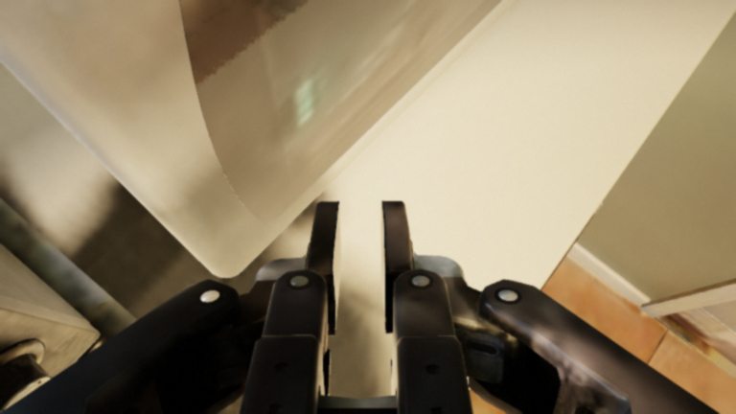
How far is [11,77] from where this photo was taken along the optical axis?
42.2cm

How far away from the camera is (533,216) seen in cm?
41.3

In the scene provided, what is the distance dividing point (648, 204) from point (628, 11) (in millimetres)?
670

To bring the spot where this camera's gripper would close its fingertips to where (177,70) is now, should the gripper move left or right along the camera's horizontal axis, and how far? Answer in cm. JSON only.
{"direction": "left", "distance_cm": 5.5}

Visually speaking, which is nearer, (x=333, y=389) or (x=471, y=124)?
(x=333, y=389)

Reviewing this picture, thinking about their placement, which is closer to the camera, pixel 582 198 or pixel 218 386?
pixel 218 386

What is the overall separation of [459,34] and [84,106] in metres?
0.28

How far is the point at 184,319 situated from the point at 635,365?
8.7 cm

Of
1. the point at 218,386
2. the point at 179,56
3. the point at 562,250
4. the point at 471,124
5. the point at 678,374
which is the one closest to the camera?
the point at 218,386

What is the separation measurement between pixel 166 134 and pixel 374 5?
0.11 metres

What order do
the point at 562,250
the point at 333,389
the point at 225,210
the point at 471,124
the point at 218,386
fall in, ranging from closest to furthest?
the point at 218,386 → the point at 225,210 → the point at 333,389 → the point at 562,250 → the point at 471,124

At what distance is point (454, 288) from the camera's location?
0.413 feet

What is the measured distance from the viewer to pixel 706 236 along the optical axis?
1.00m

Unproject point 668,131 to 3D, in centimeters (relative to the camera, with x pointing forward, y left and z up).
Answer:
(87.6, -49.1, 12.3)

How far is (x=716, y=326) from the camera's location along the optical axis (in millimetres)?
1231

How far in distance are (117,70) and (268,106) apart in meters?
0.08

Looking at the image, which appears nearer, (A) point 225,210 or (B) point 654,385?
(B) point 654,385

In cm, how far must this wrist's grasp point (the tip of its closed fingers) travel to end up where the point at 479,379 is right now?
6.0

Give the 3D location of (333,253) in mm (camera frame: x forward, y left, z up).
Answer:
(135, 9, -12)

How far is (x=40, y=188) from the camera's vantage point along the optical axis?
39.5 centimetres

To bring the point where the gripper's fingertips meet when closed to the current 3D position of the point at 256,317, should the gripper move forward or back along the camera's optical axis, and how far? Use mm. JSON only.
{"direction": "back", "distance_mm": 49}

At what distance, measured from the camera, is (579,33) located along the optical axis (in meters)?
0.47

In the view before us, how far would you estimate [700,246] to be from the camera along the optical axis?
1.04 meters

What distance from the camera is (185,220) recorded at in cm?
23.3

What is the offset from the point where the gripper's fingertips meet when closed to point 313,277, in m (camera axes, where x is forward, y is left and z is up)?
(-0.044, 0.011, -0.008)

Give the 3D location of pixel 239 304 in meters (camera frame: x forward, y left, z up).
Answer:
(0.116, 0.028, -0.021)
